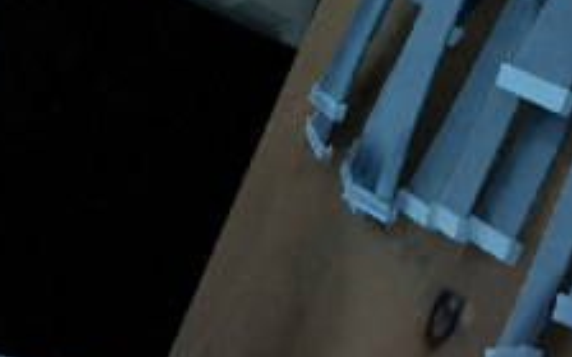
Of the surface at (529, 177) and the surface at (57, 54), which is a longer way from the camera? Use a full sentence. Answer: From the camera's viewpoint, the farther of the surface at (529, 177) and the surface at (57, 54) is the surface at (57, 54).
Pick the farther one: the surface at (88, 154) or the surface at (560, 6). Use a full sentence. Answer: Of the two, the surface at (88, 154) and the surface at (560, 6), the farther is the surface at (88, 154).
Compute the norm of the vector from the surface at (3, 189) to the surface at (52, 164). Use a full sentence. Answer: The direct distance between the surface at (3, 189) and the surface at (52, 164) works out to 18 millimetres.
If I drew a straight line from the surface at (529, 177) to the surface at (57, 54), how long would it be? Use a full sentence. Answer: Going straight from the surface at (529, 177) to the surface at (57, 54) covers 217 millimetres.
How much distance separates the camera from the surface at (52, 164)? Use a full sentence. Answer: The camera is separated from the surface at (52, 164) by 309 millimetres.
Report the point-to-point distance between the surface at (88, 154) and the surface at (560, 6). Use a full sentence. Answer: The actual distance between the surface at (88, 154) and the surface at (560, 6) is close to 220 millimetres.
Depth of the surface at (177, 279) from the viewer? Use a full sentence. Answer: The depth at the surface at (177, 279) is 328 millimetres.
